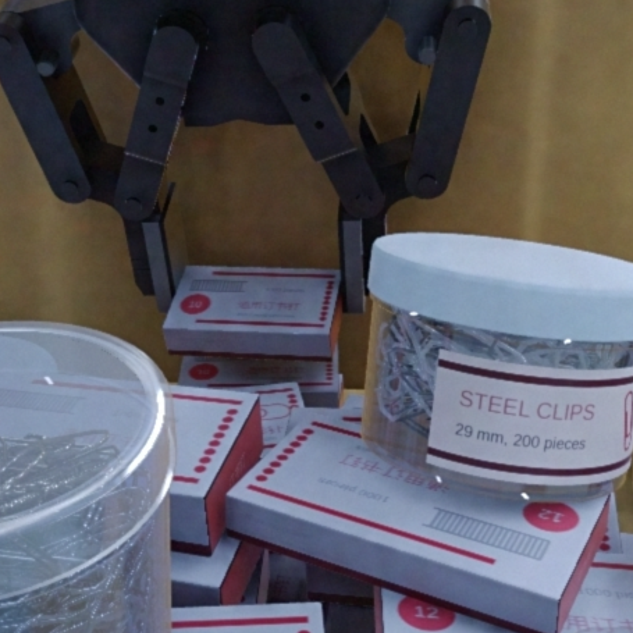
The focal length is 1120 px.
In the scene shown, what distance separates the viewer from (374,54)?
34.5 cm

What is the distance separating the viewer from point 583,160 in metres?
0.352

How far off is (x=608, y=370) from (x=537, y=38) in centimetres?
15.3

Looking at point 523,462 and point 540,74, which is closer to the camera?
point 523,462

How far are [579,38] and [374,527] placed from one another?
183 millimetres

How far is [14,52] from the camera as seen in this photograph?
295 millimetres

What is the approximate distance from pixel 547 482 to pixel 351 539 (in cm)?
3.9

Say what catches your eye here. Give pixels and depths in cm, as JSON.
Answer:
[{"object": "small staple carton", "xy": [290, 312], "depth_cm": 33.6}, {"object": "white lid tub", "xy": [555, 413], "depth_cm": 21.6}]

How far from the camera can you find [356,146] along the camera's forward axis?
305 millimetres

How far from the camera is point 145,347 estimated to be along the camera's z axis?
1.310 ft

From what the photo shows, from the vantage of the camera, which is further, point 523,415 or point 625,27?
point 625,27

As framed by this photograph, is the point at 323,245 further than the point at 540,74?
Yes

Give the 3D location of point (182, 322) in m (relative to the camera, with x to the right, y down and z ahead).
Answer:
(-0.040, 0.002, 0.337)

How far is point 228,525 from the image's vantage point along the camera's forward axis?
0.762ft

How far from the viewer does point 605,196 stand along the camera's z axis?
356 millimetres

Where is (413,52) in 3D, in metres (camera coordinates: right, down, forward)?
(0.026, -0.070, 0.296)

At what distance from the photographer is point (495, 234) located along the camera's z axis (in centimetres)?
36.6

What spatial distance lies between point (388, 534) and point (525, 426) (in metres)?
0.033
